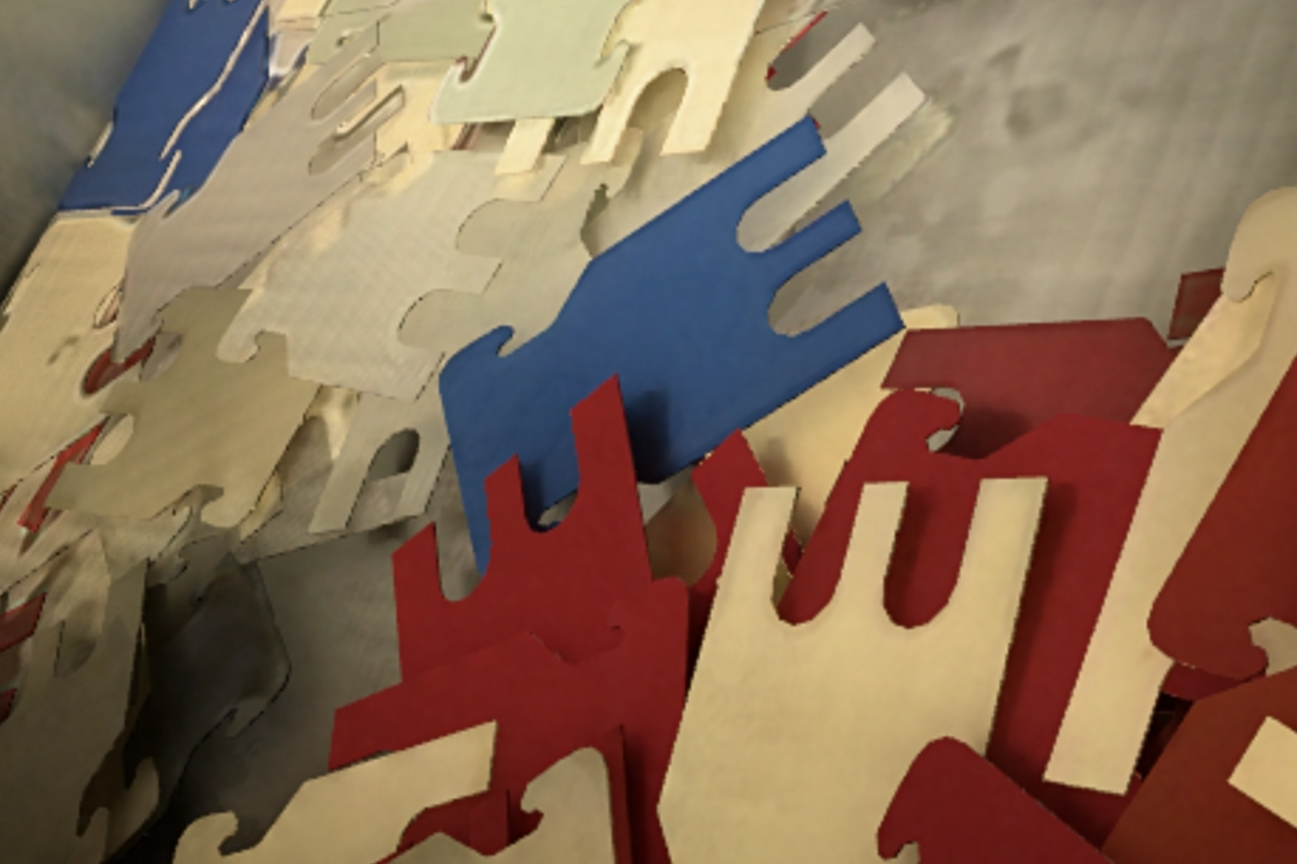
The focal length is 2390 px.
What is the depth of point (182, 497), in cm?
46.6
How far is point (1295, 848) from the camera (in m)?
0.240
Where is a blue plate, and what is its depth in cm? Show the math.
Location: (698, 279)
Opposite edges: (457, 475), (857, 221)
Apparent size = √((857 - 457)² + (475 - 221)²) = 474 px
Real size ≈ 8.0 cm
Depth = focal length × real size / apparent size = 2390 × 8.0 / 474 = 40.3 cm
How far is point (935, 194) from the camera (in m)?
0.383
